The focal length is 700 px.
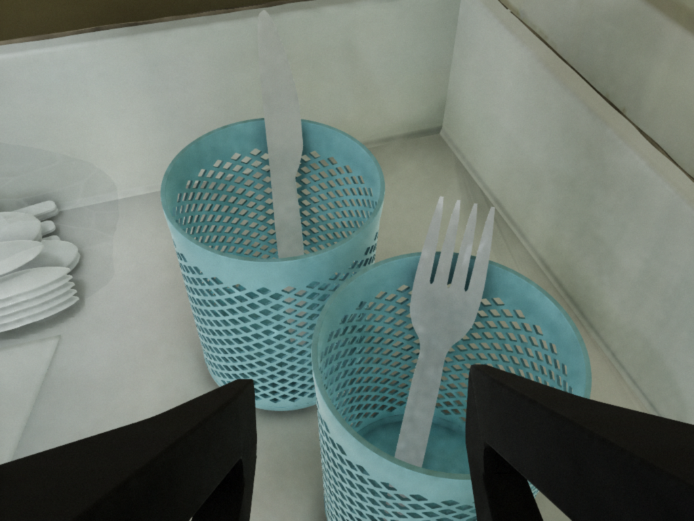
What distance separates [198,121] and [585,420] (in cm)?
39.3

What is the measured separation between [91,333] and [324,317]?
7.21 inches

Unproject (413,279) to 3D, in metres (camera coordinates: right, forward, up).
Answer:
(0.025, 0.271, -0.007)

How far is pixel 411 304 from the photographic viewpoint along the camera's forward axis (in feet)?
0.875

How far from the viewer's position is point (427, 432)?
10.96 inches

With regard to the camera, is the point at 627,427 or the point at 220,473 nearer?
the point at 627,427

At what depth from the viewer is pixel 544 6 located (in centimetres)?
37.8

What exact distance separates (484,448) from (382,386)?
0.703 feet

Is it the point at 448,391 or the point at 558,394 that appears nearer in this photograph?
the point at 558,394

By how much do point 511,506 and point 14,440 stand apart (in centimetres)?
29.3

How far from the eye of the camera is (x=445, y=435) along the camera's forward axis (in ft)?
1.088

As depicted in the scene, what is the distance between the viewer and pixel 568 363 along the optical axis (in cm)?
24.6

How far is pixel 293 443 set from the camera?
0.330 m

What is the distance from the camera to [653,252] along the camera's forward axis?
1.055 feet

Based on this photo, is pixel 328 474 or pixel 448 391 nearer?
pixel 328 474

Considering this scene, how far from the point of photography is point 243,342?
0.301 meters

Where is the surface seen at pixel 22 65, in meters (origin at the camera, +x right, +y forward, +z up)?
(-0.170, 0.370, 0.102)
